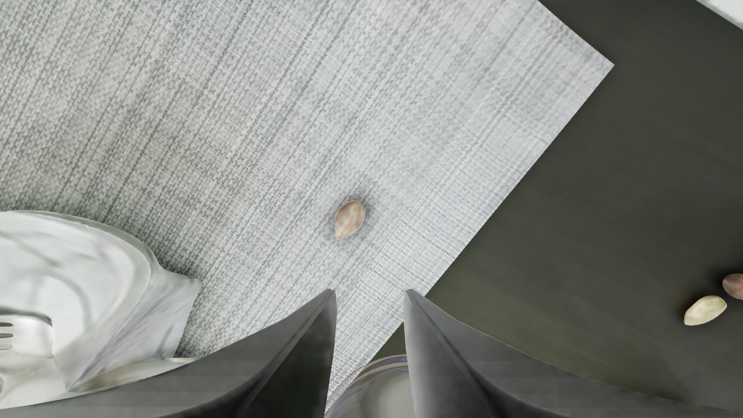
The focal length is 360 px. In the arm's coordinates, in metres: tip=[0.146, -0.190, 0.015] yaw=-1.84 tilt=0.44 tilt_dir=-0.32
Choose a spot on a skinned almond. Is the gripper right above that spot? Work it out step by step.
Skinned almond: at (699, 316)
Spot straight below the gripper: (367, 234)
Error right in the image ≈ 0.171 m
Error up in the image ≈ -0.044 m
Image right, in the arm's axes = (cos(yaw), sin(yaw)) = (cos(-1.84), sin(-1.84)) = (-0.266, -0.964)
Image up, in the arm's axes = (-sin(yaw), cos(yaw)) = (0.964, -0.266)
Move = error right * image right + error up * image up = 0.171 * (-0.266, -0.964) + (-0.044) * (0.964, -0.266) = (-0.088, -0.153) m
Goal = tip + move = (0.146, -0.190) + (-0.088, -0.153) = (0.058, -0.343) m
Length of the move = sqrt((-0.088)^2 + (-0.153)^2) = 0.177 m
Lined up (within 0.02 m)? 0.177 >= 0.02, so no
